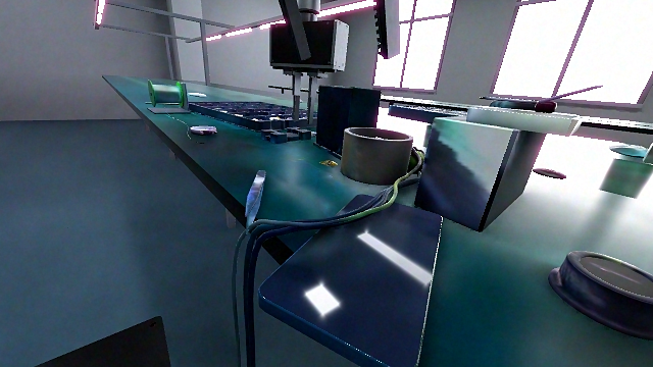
what is distance of the hollow open cylinder @ (374,154) to the camera
(Unit: millimetres)
Answer: 279 mm
What is the distance between the camera and pixel (13,226) in millimetres?
Answer: 1360 mm
i need the depth for the dark grey holder jig @ (293,132)
(Unit: millimetres)
Answer: 504 mm
Depth reading at the dark rectangular box @ (337,118) in millimetres?
Answer: 372 mm
Is the dark flat slab @ (343,279) farther from the camera than the grey reflective box @ (497,156), or is it the other way around?
Answer: The grey reflective box
For this image, determine the depth of the dark round disc @ (611,281). (Unit: millimetres)
Answer: 133 mm
For this image, determine the depth of pixel (409,166). (Unit: millimetres)
Answer: 338 mm
Of pixel (600,190) and pixel (648,277), is the latter farther from the camera?
Answer: No
